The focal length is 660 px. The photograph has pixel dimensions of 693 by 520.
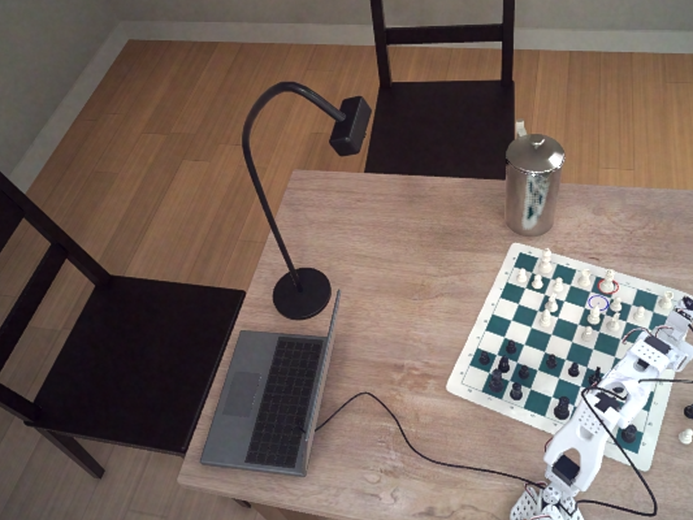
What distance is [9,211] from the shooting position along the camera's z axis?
5.072ft

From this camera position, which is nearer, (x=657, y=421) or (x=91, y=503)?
(x=657, y=421)

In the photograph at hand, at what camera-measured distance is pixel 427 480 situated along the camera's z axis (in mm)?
1099

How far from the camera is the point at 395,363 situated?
1229 millimetres

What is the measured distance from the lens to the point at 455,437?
44.53 inches

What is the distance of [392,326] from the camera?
1273 mm

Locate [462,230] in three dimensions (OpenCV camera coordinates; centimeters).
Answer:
(24.3, -6.2, 137.4)

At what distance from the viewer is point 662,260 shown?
1253 millimetres

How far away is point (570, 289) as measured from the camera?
4.099 feet

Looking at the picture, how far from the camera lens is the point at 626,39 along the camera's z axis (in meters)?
2.619

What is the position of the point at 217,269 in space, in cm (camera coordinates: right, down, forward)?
(-45.3, 3.3, 237.1)

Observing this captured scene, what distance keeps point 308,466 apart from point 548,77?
2070mm

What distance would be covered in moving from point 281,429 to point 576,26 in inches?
86.74

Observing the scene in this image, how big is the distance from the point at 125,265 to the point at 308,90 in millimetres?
1901

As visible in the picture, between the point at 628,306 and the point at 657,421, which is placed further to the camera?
the point at 628,306

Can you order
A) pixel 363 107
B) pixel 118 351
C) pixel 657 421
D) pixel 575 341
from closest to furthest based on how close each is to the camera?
pixel 363 107 < pixel 657 421 < pixel 575 341 < pixel 118 351

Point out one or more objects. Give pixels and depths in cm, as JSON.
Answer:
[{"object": "laptop", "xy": [280, 371], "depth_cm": 124.2}, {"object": "chair", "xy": [407, 141], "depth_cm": 193.8}, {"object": "metal container", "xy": [532, 189], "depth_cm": 121.6}]

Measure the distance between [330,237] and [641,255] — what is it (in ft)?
2.070
